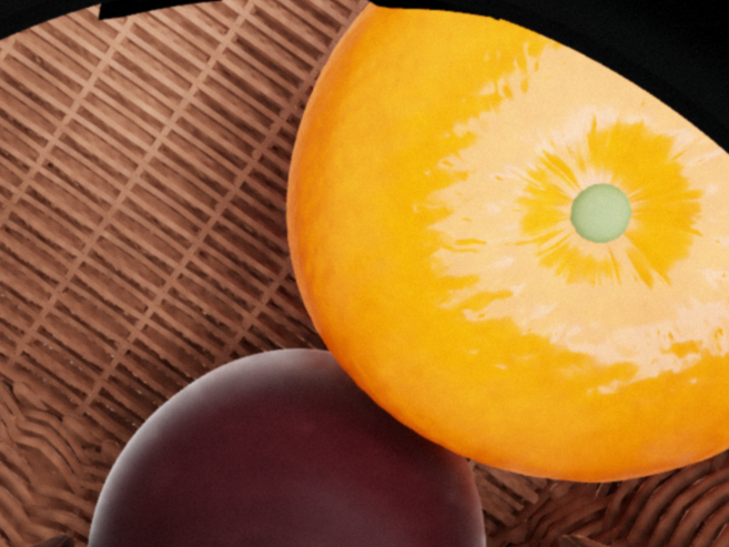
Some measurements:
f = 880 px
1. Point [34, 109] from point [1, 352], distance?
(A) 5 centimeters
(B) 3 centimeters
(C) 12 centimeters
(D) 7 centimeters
A
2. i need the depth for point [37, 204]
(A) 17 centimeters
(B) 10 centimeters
A
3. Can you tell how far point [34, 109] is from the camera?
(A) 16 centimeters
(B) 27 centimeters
A
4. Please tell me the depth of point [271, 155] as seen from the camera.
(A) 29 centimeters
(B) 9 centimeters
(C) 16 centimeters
C
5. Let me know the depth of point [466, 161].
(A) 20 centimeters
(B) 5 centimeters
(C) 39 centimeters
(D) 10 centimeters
D
